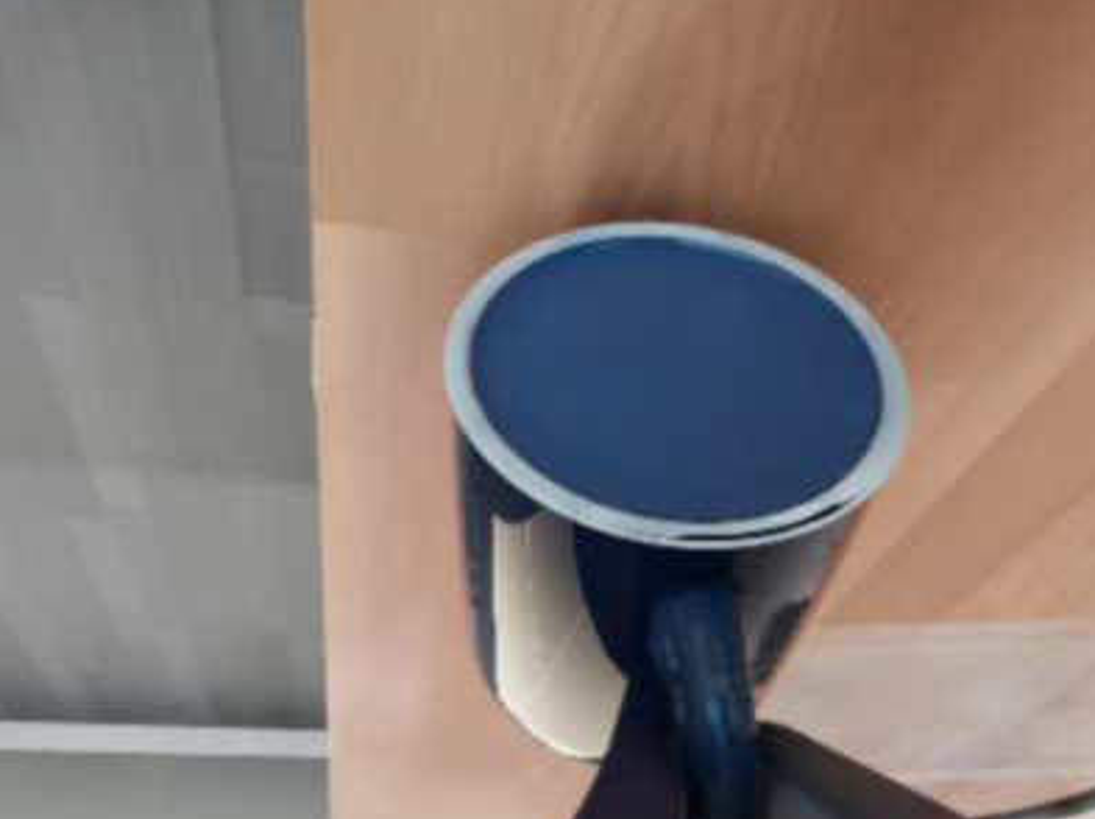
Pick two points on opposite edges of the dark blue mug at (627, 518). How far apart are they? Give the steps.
Actual size ≈ 12.0 cm
Edge pixels: (543, 746), (732, 234)
Apparent size = √((732 - 543)² + (746 - 234)²) = 546 px
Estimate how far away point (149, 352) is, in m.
1.408
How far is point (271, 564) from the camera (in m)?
1.958
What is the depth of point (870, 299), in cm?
19.8
